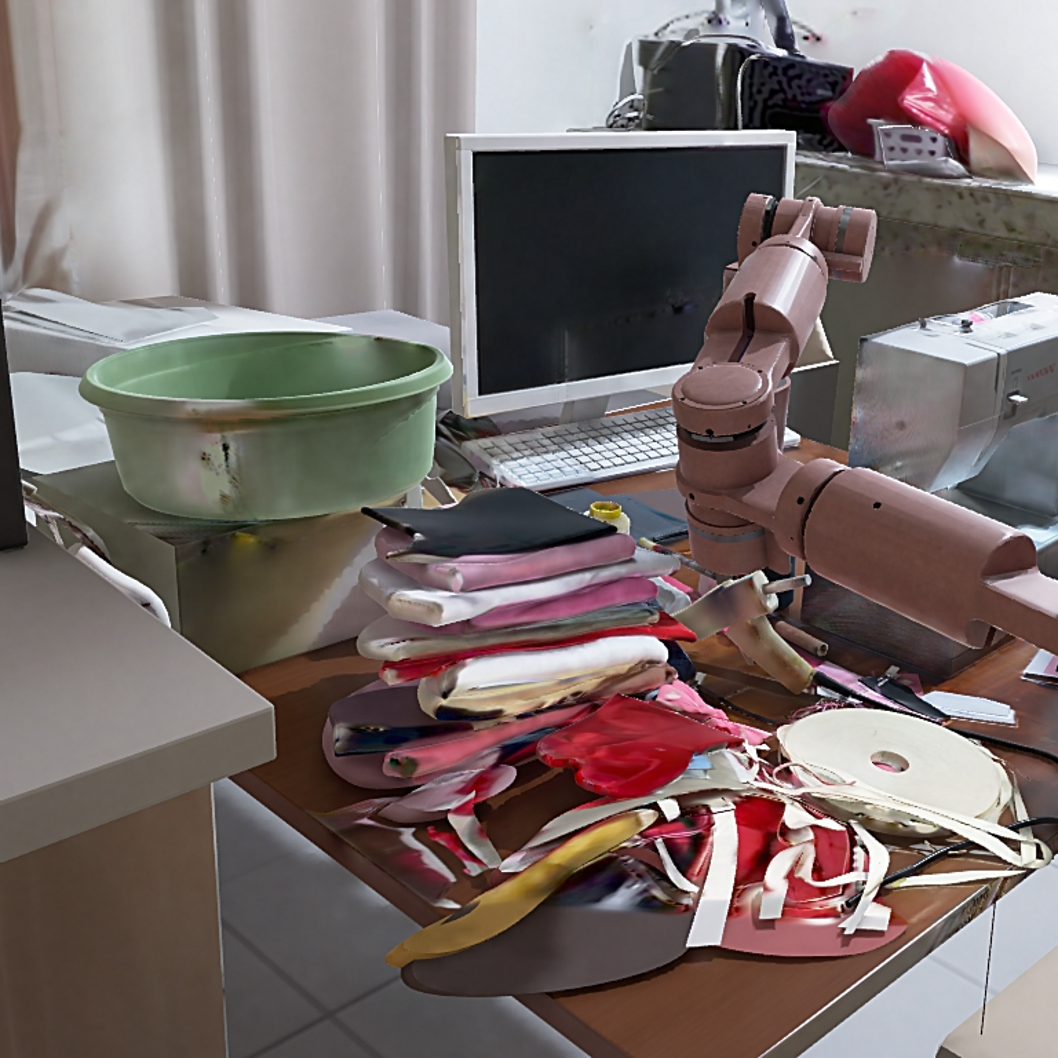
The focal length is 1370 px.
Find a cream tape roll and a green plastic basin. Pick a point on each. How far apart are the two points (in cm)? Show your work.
Cream tape roll: at (952, 772), depth ≈ 108.1 cm
Green plastic basin: at (305, 390), depth ≈ 134.5 cm
Difference in the image plane ≈ 67.2 cm
Depth difference = 134.5 − 108.1 = 26.4 cm
Straight-line distance = √(difference in the image plane² + depth difference²) = √(67.2² + 26.4²) = 72.2 cm
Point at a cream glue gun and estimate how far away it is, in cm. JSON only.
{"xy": [704, 620], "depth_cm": 122.0}
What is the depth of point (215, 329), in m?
1.949
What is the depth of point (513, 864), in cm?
91.4
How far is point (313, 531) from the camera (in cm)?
118.4
